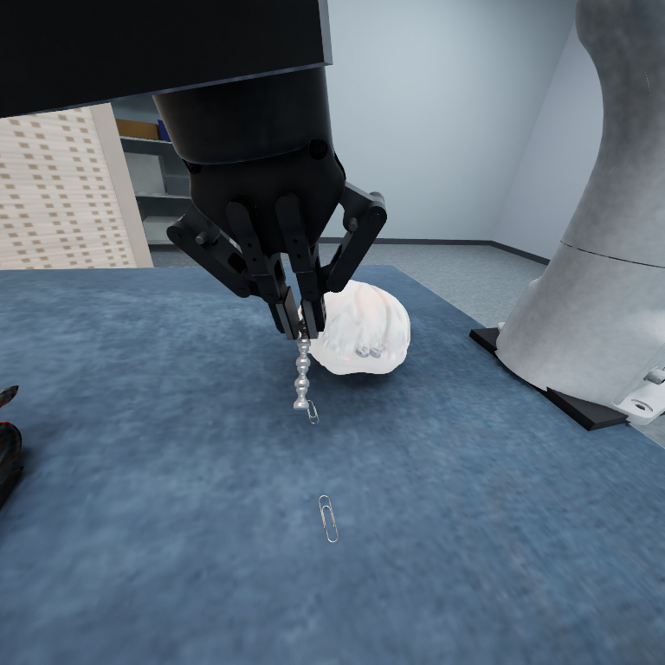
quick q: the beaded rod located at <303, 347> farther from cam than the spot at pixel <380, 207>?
Yes
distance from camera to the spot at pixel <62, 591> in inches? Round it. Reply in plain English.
The range from the camera to the spot at pixel <62, 591> is 5 inches.
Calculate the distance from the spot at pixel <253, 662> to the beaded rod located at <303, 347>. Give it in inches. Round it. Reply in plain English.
Measured in 3D, the distance from the spot at pixel <253, 662> to the beaded rod located at <303, 347> is 6 inches.
